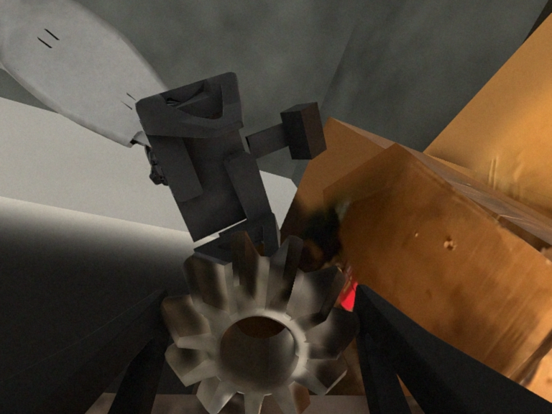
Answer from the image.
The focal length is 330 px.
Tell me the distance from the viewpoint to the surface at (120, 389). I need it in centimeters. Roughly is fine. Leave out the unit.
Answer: 9
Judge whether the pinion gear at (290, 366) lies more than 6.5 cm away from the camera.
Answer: Yes.
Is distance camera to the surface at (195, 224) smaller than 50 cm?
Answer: Yes.
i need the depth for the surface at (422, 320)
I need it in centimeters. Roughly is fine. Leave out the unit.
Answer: 53
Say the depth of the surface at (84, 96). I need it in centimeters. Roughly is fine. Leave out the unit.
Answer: 29
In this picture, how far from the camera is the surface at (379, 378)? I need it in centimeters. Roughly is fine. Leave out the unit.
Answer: 9
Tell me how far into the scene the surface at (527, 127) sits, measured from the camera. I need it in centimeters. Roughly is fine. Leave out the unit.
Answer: 56
